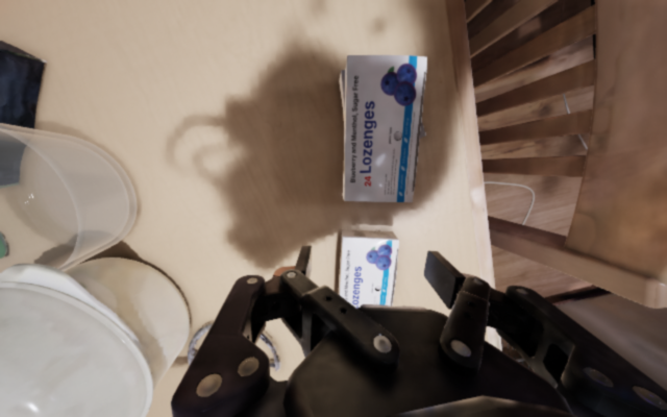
Query: I need the offset from my fingertips to the round container at pixel (158,329) along my own left/right, up/down and forward/back axes.
Result: 23 cm left, 12 cm down, 4 cm forward
Query: Identify the one nearer the gripper fingertips: pixel (631,88) or the small white box at pixel (383,160).
Result: the small white box at pixel (383,160)
Query: Distance, please: fingertips to pixel (502,67).
Result: 32 cm
Query: How long is a straight line from the fingertips to pixel (339,119)?
Result: 15 cm
